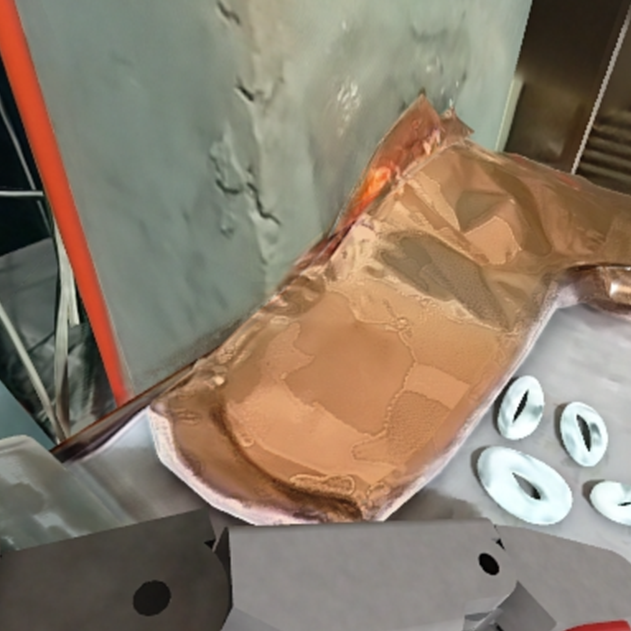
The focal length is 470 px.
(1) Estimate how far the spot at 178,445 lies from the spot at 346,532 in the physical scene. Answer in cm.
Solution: 14.2 centimetres
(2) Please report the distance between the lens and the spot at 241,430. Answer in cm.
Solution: 23.9 centimetres
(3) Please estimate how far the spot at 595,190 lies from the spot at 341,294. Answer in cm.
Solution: 31.3 centimetres
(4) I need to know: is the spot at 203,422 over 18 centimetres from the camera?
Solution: yes
